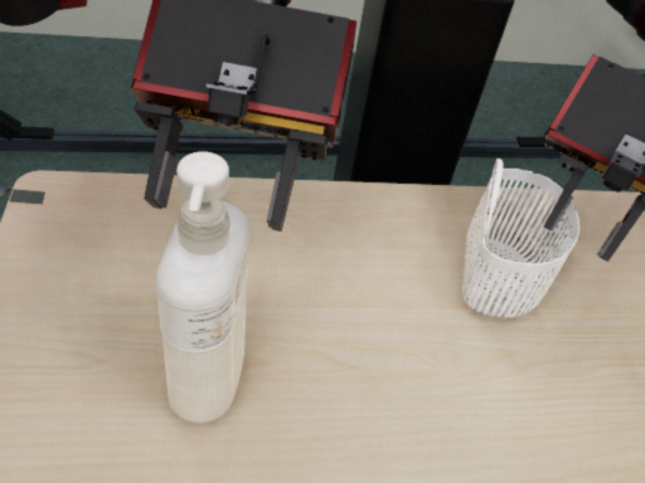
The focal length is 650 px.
Question: Figure out whether the white plastic slotted basket at 476,240 or the point at 207,390 is nearer the camera.
Answer: the point at 207,390

Question: Verify: the point at 357,249 has smaller depth from the camera than the point at 488,401.
Answer: no

Question: Which would the camera see as farther away: the point at 140,74 or the point at 437,380?
Answer: the point at 437,380

Question: From this vantage point, how far off is the point at 6,472?
Answer: 19.8 inches

Question: what depth is the point at 34,308 at
Answer: 23.9 inches

Question: what is distance between the point at 488,401 and the white plastic slotted basket at 476,240
Answer: 6.1 inches

